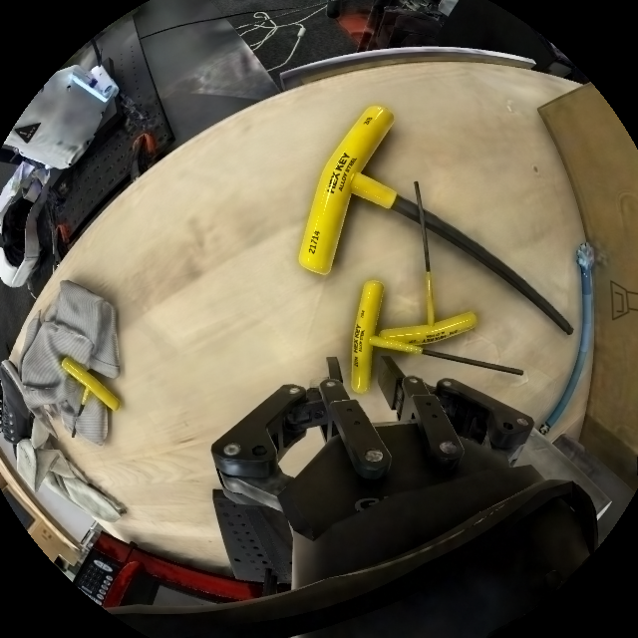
1. 10 centimetres — is the blue cord seen at x=585, y=265 closer than that to the camera? (Y/N)
N
2. Looking at this photo, what's the depth of the spot at pixel x=240, y=104? A rough figure will do. Answer in a sentence.
The depth is 23 centimetres.
3. Depth to the spot at pixel x=472, y=436, please. A rough figure will do. Answer in a sentence.
It's about 10 centimetres away.
4. I need the actual distance from the white cloth seen at x=113, y=509 to the blue cord seen at x=585, y=265, not the on-screen one. A rough figure will do. Tell me briefly.
About 73 centimetres, straight-line.
5. I want to know how far the gray cloth seen at x=85, y=333 is from the spot at pixel x=187, y=466. A rough figure will do. Answer in a sentence.
That's roughly 17 centimetres.
